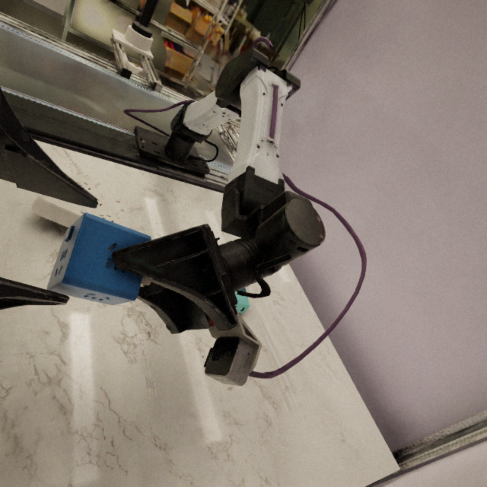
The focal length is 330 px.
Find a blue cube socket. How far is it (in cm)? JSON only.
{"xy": [79, 248], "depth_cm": 25.7}
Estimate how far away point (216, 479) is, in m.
0.401
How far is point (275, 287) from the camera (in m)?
0.745
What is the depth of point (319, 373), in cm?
62.6
